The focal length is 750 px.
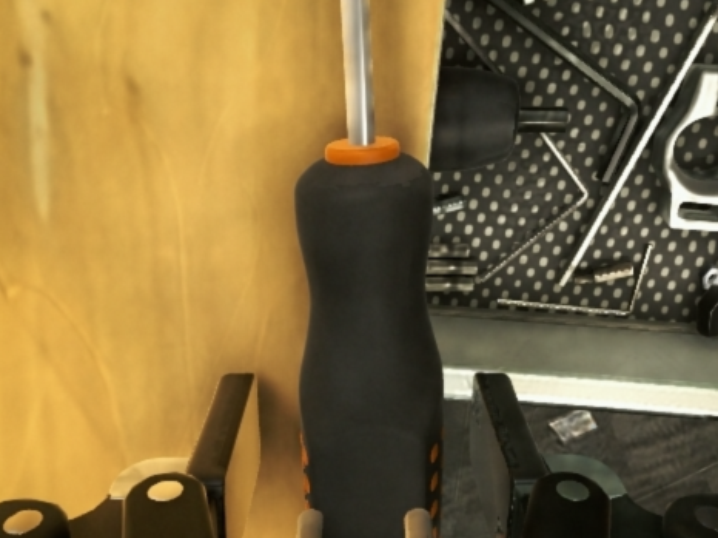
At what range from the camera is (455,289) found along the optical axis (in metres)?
0.270

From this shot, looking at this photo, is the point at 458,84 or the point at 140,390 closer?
the point at 140,390

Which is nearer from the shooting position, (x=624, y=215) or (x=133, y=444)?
(x=133, y=444)

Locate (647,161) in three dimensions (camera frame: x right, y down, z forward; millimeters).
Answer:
(98, -37, 254)

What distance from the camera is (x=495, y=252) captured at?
0.269 m

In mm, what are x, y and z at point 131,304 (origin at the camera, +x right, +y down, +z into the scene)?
(-46, 7, 150)

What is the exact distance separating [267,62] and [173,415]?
77 mm

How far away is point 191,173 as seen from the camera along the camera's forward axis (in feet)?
0.458

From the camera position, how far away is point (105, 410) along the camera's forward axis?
0.524ft

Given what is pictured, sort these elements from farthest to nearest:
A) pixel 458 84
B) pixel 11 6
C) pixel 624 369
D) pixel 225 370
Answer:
pixel 624 369 > pixel 458 84 > pixel 225 370 > pixel 11 6

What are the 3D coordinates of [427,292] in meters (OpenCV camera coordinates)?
(0.025, 0.009, 0.277)

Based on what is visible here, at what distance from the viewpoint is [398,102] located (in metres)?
0.132

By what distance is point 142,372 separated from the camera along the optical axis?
6.13 inches

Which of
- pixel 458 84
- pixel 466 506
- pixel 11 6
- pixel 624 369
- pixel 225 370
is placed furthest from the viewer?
pixel 466 506

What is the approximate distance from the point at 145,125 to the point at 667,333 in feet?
0.688

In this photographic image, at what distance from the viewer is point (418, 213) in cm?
11.8

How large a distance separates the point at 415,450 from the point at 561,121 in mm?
136

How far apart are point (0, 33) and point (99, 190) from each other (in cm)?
3.2

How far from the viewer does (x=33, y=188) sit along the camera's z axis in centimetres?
14.3

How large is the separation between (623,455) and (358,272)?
1.172m

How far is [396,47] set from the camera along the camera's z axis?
5.08 inches
